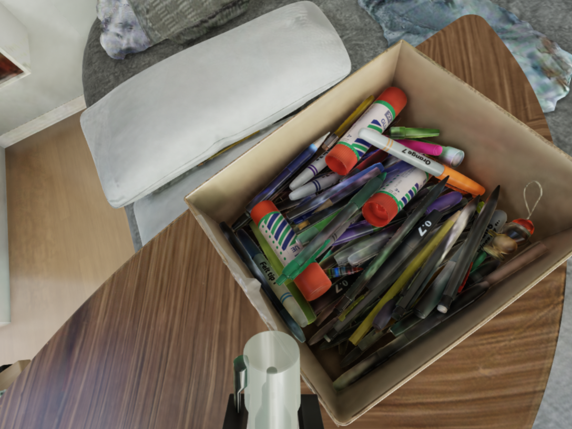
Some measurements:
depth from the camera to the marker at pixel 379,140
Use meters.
0.272 meters.
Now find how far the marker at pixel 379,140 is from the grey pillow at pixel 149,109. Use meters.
0.622 meters.
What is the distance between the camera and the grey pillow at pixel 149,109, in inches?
28.0 inches.
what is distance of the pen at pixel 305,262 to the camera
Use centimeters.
24.8 centimeters.
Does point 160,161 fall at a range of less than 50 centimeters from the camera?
Nope.
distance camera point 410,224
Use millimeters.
268 millimeters.
